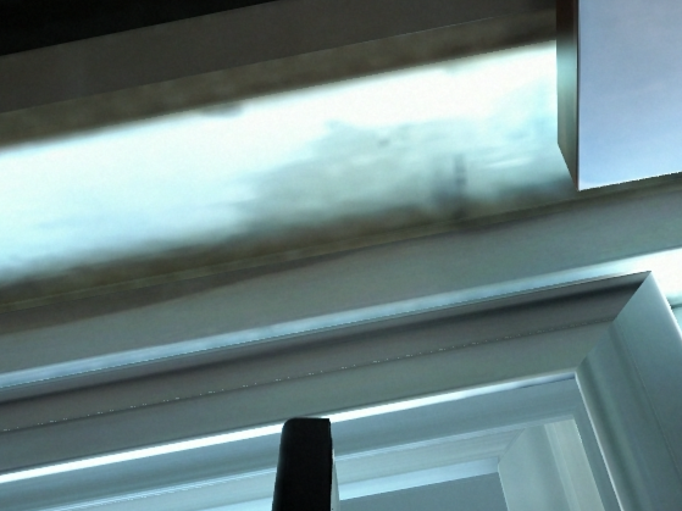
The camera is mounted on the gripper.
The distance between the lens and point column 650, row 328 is 32.7 cm.
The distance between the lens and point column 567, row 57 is 25.0 cm.
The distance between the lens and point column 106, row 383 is 34.4 cm.
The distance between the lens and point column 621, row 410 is 30.8 cm.
